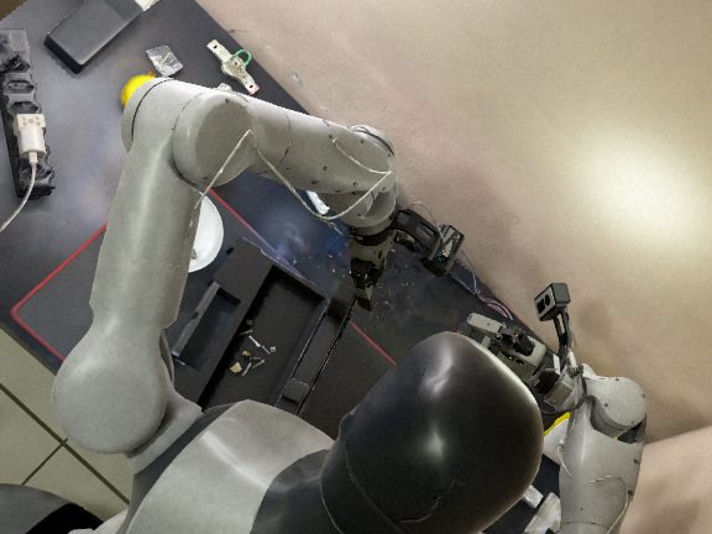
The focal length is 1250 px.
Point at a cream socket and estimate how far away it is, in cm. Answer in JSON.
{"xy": [231, 64], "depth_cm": 200.0}
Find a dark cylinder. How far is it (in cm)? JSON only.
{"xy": [470, 277], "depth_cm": 211.2}
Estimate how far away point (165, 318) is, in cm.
130.5
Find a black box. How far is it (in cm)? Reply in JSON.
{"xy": [74, 50], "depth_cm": 186.7}
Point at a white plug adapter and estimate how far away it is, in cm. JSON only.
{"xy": [31, 126], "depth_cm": 175.8}
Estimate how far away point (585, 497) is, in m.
1.718
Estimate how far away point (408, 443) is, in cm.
109.6
